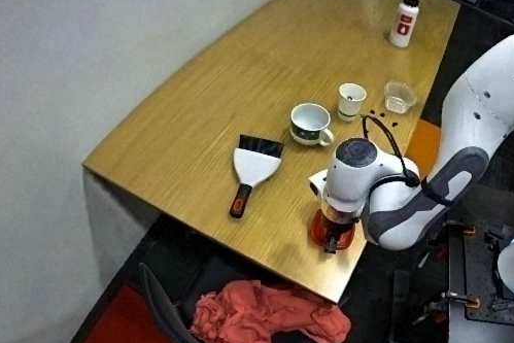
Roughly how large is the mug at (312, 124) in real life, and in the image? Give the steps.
Actual span ≈ 11.2 cm
Endpoints: (290, 124), (328, 124)
Span in the image = 328 - 290 = 38 px
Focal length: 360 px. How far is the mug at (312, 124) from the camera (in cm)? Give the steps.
Distance from the camera = focal length · actual span / span in the image = 360 · 11.2 / 38 = 106.1 cm
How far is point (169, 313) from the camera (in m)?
0.823
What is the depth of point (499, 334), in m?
0.782
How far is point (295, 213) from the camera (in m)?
0.982
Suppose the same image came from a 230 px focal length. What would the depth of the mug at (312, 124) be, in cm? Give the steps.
Distance from the camera = focal length · actual span / span in the image = 230 · 11.2 / 38 = 67.8 cm
